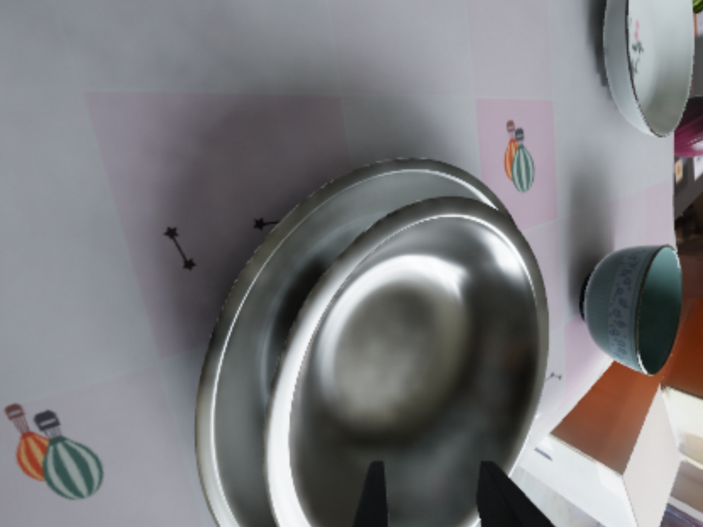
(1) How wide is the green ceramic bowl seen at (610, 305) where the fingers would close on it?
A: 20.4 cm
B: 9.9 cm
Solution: B
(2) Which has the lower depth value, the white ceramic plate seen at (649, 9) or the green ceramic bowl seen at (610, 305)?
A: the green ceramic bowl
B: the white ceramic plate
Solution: A
